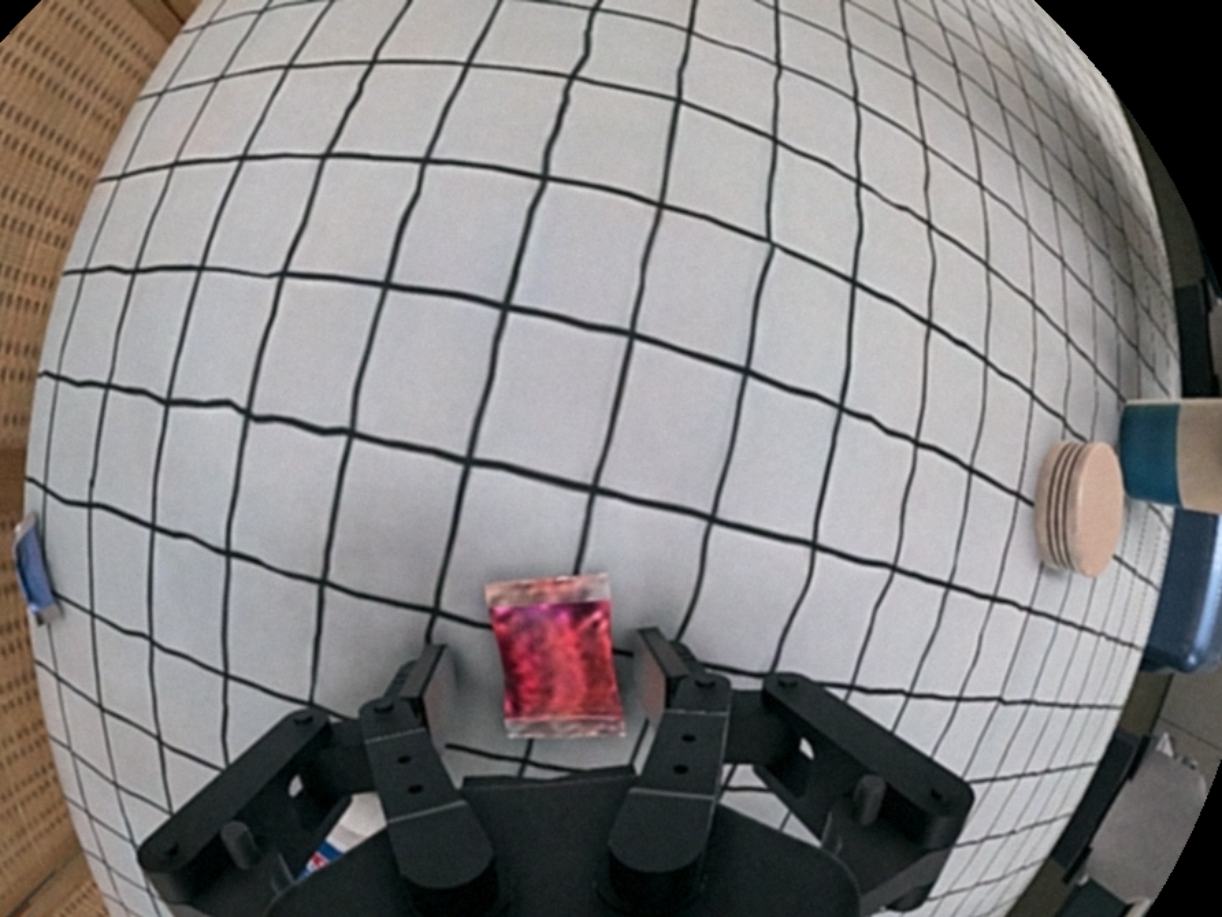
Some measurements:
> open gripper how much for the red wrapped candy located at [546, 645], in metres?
0.03 meters or so.
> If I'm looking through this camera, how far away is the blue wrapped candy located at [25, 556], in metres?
It's roughly 0.14 meters from the lens.
